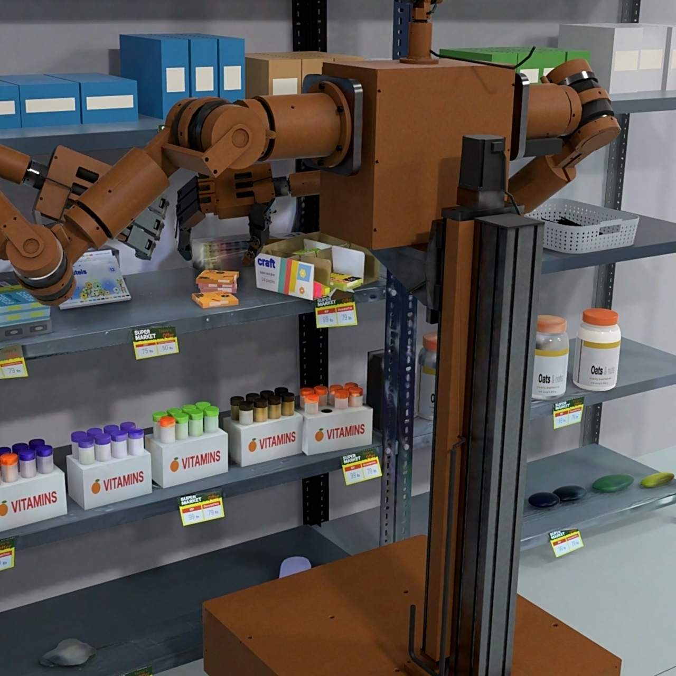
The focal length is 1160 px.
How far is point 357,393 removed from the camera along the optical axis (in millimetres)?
2698

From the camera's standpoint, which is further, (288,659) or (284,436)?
(284,436)

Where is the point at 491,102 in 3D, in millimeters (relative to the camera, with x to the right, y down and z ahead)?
(264, -404, 1982)

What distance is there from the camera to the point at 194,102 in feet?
5.778

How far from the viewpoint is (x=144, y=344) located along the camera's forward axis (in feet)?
7.519

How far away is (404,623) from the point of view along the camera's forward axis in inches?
90.73

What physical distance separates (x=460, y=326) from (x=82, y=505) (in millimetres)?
942

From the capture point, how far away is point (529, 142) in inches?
82.81

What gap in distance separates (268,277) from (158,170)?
2.614 feet

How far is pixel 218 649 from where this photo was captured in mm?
2328

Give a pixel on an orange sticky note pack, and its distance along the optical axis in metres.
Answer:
[220,276], 2.543 metres

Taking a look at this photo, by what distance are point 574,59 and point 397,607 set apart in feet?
3.740

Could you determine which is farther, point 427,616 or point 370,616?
point 370,616

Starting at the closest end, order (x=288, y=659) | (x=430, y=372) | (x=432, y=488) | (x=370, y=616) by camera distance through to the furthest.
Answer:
(x=432, y=488) < (x=288, y=659) < (x=370, y=616) < (x=430, y=372)

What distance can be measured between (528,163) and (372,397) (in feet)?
2.549

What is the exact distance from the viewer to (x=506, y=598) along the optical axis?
2024 mm

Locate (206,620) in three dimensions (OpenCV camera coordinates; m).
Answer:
(-0.267, 0.575, 2.353)

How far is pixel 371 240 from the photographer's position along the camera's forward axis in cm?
191.5
